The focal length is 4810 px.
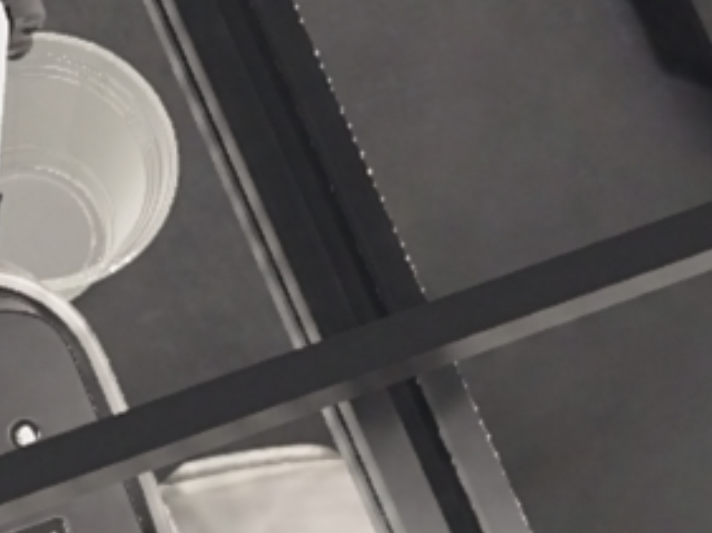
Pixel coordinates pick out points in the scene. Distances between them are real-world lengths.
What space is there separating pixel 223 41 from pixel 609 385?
913 mm

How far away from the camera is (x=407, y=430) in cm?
80.4

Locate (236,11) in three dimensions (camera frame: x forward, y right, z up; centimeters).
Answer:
(82.9, -2.1, 4.4)

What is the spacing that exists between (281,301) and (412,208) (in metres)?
0.920

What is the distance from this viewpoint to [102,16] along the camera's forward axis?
175.1 centimetres

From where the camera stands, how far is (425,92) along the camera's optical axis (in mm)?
1755

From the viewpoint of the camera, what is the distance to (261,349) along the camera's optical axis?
1711 millimetres

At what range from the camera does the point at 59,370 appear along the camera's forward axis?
1307 millimetres

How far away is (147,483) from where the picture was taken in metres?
1.350

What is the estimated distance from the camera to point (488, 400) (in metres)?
1.714

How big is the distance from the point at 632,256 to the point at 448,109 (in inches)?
37.52

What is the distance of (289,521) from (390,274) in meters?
0.568

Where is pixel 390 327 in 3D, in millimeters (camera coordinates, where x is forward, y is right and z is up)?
(793, 6, -10)

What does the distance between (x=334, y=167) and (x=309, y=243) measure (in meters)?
0.015

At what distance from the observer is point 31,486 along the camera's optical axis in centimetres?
77.5

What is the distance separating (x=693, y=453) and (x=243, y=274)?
6.78 inches

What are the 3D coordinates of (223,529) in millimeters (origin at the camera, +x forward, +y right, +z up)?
(1367, -38, -75)

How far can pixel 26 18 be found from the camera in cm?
139.6
